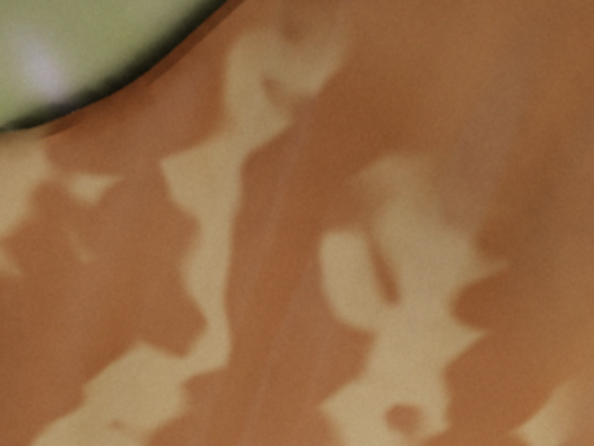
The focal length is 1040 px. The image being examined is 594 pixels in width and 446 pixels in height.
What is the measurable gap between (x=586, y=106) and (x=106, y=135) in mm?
45

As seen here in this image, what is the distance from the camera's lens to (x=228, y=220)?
103mm

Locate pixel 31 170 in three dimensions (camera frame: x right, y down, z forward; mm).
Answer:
(-26, -5, 99)

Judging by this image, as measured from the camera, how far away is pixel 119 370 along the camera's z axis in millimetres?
115

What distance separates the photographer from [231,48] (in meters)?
0.092

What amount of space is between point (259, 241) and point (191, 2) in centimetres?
2.5

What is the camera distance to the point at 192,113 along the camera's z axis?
0.312 ft

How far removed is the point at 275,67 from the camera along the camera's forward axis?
0.309 ft

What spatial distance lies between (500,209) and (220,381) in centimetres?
3.6

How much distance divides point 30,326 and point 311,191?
35 millimetres

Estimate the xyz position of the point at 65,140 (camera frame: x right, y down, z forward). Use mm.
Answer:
(-22, -8, 97)

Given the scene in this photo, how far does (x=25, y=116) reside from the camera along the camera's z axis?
0.101m

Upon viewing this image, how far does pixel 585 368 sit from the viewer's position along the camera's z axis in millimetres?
117

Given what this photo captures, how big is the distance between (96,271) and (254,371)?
2.2 centimetres

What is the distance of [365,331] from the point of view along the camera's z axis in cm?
11.2

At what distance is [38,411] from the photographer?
0.382 feet

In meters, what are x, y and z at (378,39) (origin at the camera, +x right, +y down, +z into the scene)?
(0.007, -0.016, 0.092)
